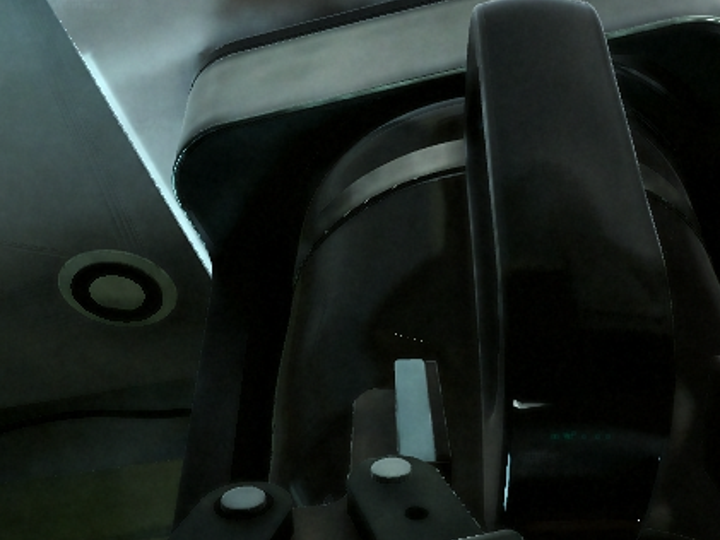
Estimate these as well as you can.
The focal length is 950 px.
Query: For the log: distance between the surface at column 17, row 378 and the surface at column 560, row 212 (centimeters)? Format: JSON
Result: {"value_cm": 63}
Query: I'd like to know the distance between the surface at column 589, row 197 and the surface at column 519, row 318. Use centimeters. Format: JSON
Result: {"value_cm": 3}
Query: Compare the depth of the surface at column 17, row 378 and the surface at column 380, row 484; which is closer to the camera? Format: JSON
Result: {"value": "surface at column 380, row 484"}
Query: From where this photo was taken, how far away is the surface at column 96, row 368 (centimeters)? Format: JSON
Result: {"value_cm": 72}
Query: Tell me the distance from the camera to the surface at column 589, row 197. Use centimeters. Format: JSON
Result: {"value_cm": 18}
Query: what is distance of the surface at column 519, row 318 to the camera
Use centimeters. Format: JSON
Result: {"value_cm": 17}
